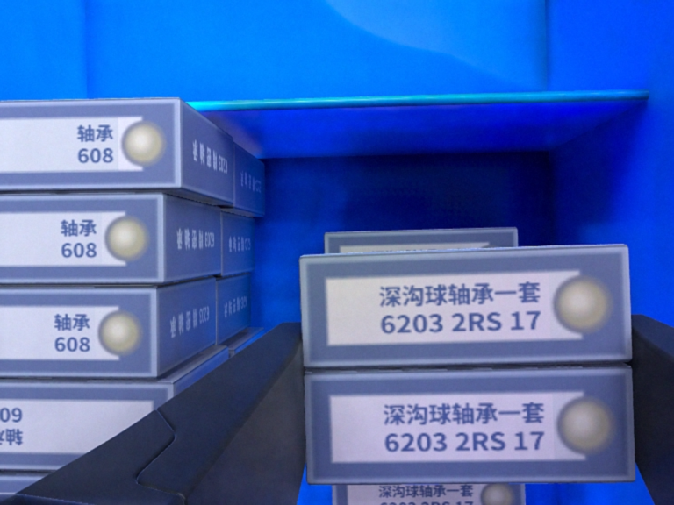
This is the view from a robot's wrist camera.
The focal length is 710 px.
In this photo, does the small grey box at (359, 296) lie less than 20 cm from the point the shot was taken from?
Yes.
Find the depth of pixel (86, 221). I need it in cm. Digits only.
12.4
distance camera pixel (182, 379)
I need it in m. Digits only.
0.129
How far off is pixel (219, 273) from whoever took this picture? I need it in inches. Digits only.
6.6
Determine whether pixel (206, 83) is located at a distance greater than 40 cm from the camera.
No.
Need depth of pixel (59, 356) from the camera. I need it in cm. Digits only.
12.4
